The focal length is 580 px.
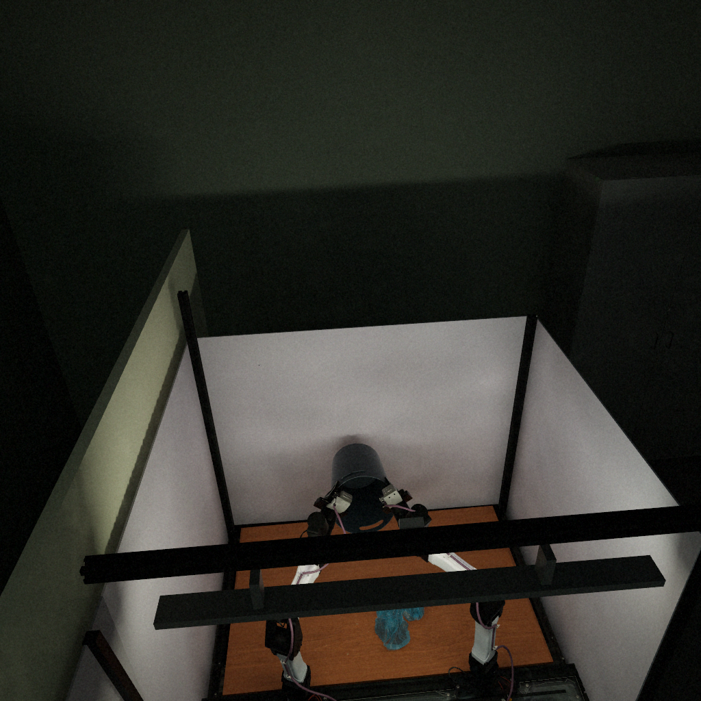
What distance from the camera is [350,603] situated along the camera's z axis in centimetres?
118.5

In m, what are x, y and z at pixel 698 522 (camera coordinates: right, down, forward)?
(0.712, 0.352, 1.180)

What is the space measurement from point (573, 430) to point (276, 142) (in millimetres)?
2147

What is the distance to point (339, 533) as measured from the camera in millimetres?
2454

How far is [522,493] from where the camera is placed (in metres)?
2.36

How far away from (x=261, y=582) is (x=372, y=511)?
3.137ft

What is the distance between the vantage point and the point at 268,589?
48.03 inches

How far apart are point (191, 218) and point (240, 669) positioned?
90.25 inches

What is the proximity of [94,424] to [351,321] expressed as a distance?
2493mm

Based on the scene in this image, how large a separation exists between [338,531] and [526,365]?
1051 millimetres

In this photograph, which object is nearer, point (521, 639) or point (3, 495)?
point (521, 639)

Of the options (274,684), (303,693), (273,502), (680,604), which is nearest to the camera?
(680,604)

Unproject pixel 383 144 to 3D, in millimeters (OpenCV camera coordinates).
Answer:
(180, -1118, 3124)

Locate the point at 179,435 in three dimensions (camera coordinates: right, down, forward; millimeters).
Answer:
(-542, 268, 1832)

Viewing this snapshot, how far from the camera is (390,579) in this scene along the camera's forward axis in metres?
1.23

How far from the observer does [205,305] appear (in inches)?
138.85

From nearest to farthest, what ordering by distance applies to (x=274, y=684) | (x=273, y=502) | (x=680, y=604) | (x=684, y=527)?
(x=684, y=527) → (x=680, y=604) → (x=274, y=684) → (x=273, y=502)

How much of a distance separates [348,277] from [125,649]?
2550 mm

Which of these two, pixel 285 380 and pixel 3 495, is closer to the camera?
pixel 285 380

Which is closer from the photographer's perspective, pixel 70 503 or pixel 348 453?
pixel 70 503

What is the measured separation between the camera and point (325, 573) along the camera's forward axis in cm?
228.6

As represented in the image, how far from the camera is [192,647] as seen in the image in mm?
1808

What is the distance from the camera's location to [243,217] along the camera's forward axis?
326.6 cm
